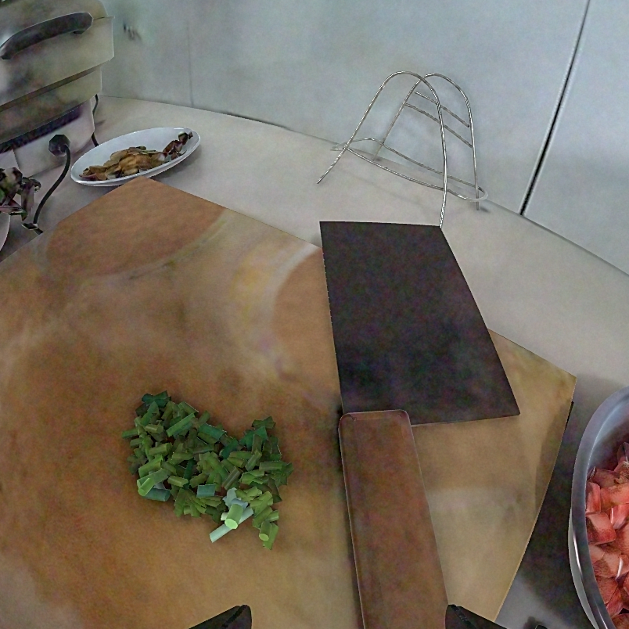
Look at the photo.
How far should I advance the hand so its fingertips are level with the cleaver at <446, 368>? 0.140 m
Which way is the spot at pixel <431, 489>, left or right of the gripper jaws? right
Measure the gap from the fingertips to the spot at pixel <144, 313>. 0.219 m
